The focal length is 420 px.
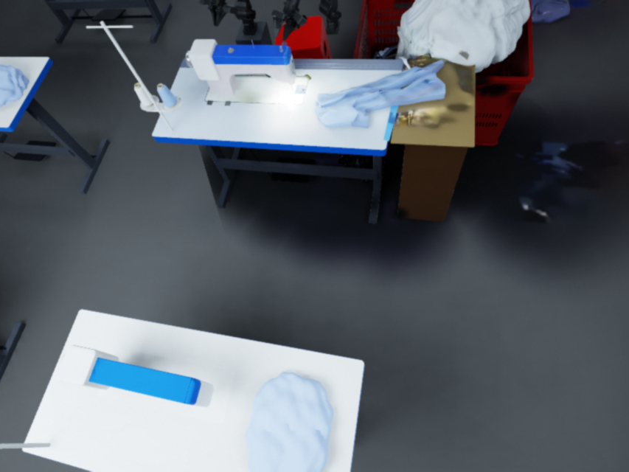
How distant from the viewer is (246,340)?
58.22 inches

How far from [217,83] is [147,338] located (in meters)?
1.190

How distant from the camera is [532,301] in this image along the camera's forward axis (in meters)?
2.156

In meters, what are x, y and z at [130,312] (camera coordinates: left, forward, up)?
(1.078, 2.392, -0.448)

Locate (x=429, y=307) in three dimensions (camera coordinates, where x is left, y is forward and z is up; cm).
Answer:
(-59.3, 220.1, -37.2)

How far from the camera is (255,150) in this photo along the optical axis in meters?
2.791

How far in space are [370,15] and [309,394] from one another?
219.0cm

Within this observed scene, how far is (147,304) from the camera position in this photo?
2399 millimetres

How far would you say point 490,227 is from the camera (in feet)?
7.712

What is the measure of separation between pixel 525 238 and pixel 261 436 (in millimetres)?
1749

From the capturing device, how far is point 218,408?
138.9 cm

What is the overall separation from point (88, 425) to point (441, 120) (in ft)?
5.850

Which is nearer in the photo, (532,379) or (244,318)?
(532,379)

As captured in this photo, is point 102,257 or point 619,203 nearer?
point 619,203

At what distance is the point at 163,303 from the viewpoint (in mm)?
2392

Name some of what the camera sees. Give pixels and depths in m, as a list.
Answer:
- white blue sewing machine [285, 84]: 1.990 m
- brown cardboard box [419, 125]: 1.784 m

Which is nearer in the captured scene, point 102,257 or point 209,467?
point 209,467

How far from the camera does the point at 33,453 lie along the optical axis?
139.6 centimetres
